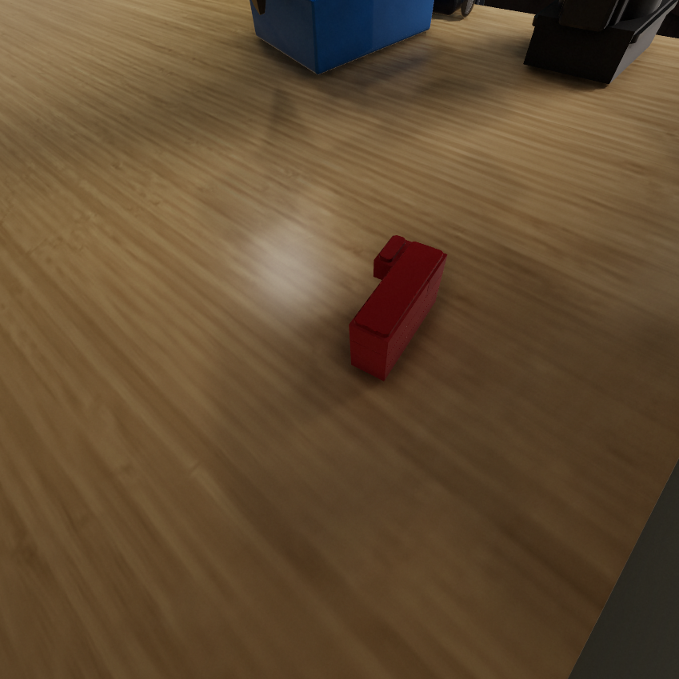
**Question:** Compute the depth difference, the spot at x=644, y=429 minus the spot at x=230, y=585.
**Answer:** 24 mm.

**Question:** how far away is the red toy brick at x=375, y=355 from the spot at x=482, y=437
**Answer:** 50 mm.

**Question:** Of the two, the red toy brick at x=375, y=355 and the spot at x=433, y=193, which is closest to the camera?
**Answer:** The red toy brick at x=375, y=355.

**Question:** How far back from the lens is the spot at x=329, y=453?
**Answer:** 136 mm.

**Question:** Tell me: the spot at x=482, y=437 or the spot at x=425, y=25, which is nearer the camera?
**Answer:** The spot at x=482, y=437.

